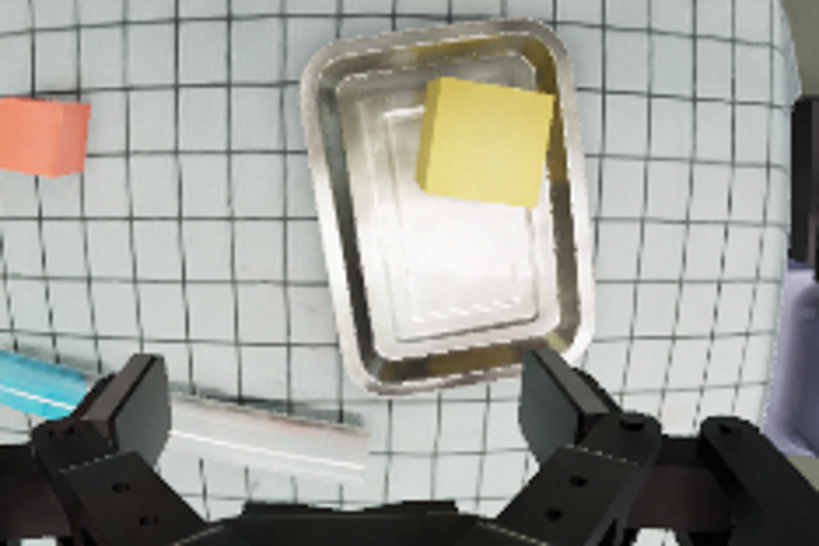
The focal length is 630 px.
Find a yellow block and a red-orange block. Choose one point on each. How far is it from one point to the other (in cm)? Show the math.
Yellow block: pixel (498, 155), depth ≈ 36.0 cm
Red-orange block: pixel (33, 127), depth ≈ 38.5 cm
Difference across the image ≈ 29.9 cm
Depth difference = 38.5 − 36.0 = 2.5 cm
Total distance = √(difference across the image² + depth difference²) = √(29.9² + 2.5²) = 30.0 cm
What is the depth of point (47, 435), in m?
0.098
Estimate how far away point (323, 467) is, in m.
0.429
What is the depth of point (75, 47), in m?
0.419
